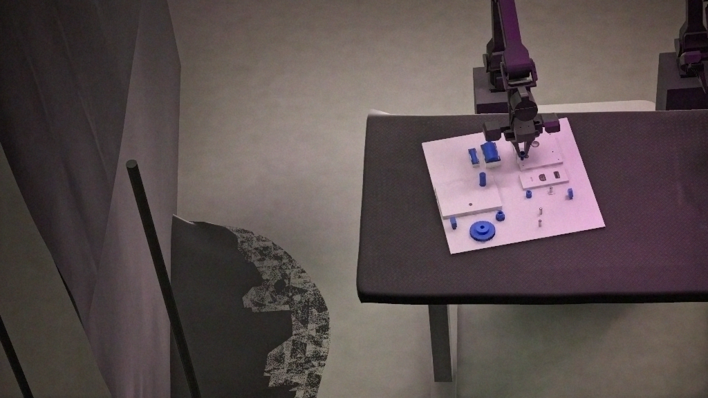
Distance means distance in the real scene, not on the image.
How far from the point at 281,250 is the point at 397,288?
I'd say 1.14 metres.
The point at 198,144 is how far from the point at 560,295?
Just about 1.83 metres.
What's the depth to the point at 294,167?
Close to 5.25 metres.
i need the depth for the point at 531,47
Roughly 5.53 metres from the viewpoint.
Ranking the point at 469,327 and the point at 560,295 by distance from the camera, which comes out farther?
The more distant is the point at 469,327.
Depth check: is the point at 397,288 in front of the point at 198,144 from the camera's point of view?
yes
